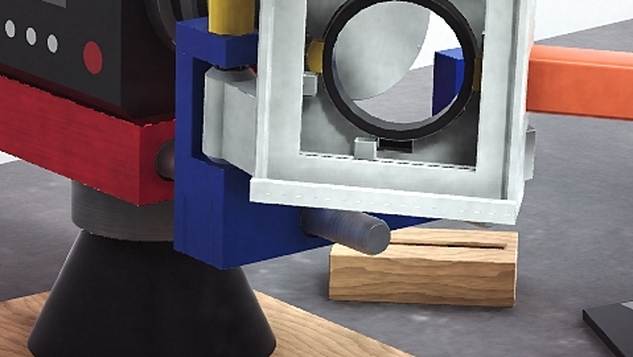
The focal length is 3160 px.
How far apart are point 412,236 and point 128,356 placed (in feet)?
0.608

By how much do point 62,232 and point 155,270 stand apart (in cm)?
21.3

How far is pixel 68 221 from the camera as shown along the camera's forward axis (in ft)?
4.338

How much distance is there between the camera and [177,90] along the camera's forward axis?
3.260 ft

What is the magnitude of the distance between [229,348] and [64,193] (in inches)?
10.65

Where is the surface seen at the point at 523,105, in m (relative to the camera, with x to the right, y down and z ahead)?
(0.062, -0.022, 0.936)

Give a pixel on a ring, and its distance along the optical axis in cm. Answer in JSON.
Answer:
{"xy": [397, 139], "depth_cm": 96.3}

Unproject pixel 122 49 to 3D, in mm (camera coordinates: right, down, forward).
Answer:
(-65, -43, 1054)

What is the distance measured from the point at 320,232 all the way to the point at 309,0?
0.273 ft

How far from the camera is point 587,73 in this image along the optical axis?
0.938m

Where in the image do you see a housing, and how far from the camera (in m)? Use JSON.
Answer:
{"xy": [259, 111], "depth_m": 0.948}

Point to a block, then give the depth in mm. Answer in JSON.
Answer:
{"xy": [480, 278], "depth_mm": 1218}

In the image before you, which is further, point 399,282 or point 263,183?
point 399,282

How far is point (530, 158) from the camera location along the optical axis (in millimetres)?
960

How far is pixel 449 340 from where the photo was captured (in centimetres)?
118.6

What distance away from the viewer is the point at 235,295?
1.117 metres

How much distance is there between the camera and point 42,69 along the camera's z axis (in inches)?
42.98

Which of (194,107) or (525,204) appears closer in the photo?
(194,107)

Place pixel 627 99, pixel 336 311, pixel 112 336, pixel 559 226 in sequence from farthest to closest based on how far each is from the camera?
1. pixel 559 226
2. pixel 336 311
3. pixel 112 336
4. pixel 627 99

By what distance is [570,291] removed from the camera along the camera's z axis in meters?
1.244
